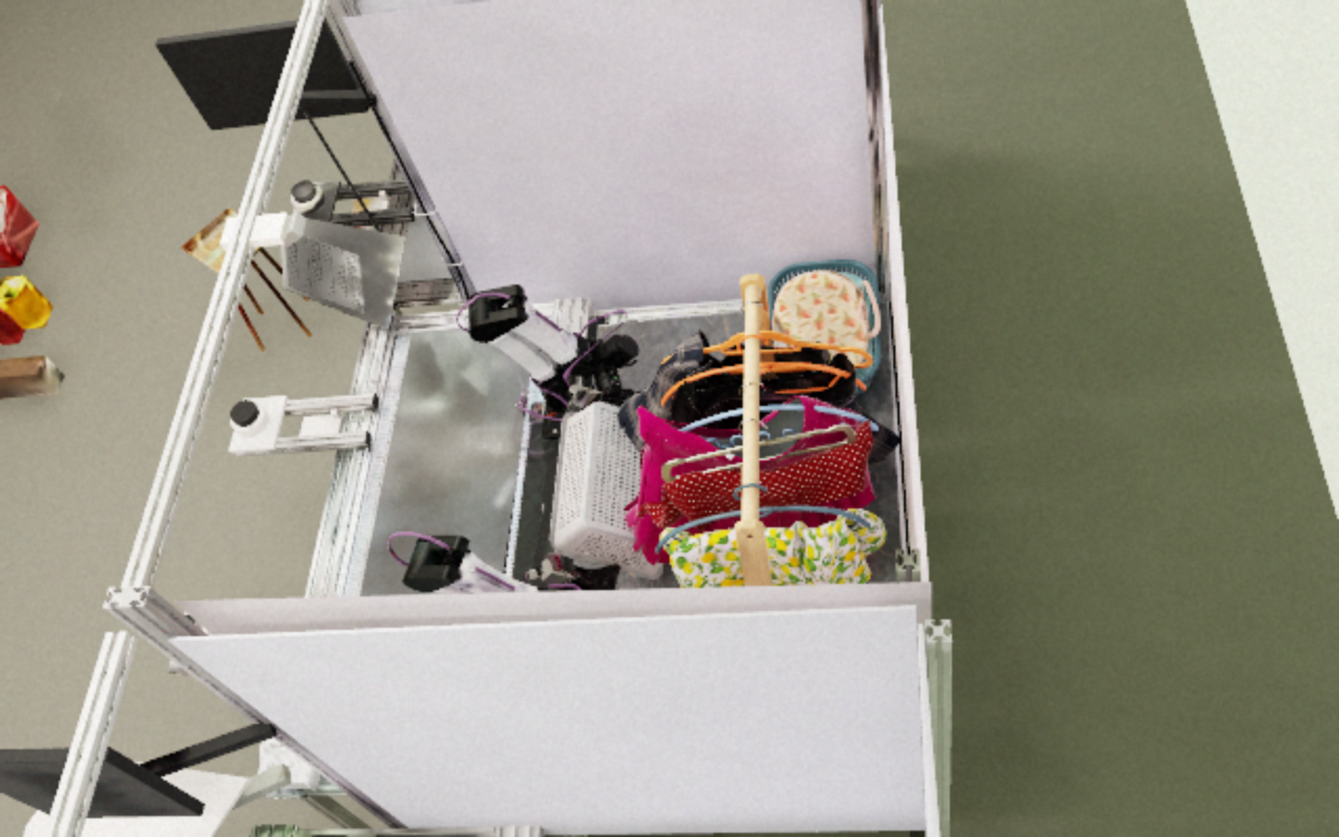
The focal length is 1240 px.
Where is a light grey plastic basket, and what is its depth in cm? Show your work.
Pixel: (576, 526)
Edge pixels: (577, 412), (608, 564)
Size in the image = √((608 − 577)² + (564 − 412)²) = 155 px
Actual size ≈ 33.6 cm
Depth = focal length × actual size ÷ size in the image = 1240 × 33.6 ÷ 155 = 268.8 cm
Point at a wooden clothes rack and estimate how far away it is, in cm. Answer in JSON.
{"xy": [750, 530], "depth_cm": 200.2}
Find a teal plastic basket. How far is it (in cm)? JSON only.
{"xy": [810, 266], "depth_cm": 292.4}
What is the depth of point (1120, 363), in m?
3.61
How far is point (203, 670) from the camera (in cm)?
180.8
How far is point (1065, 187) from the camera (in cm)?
401.2
